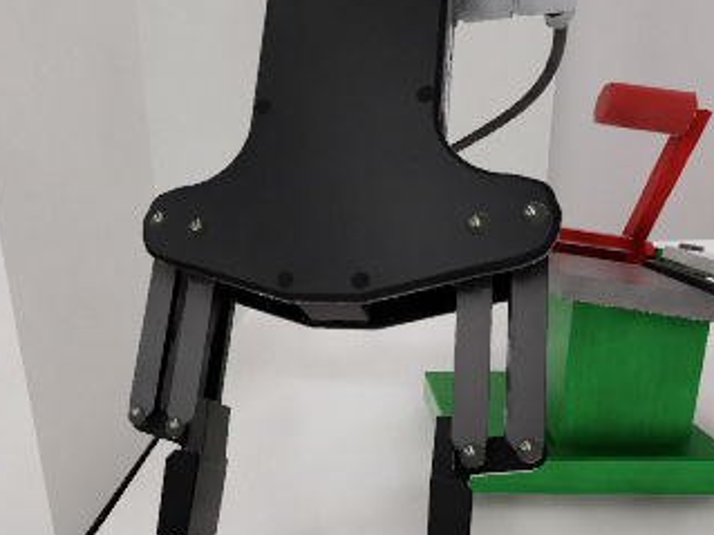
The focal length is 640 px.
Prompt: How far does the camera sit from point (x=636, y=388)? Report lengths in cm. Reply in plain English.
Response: Around 25.7 cm.

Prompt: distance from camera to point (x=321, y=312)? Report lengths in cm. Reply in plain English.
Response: 14.7 cm or so.

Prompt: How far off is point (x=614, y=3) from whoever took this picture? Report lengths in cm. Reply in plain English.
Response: The depth is 149.2 cm.

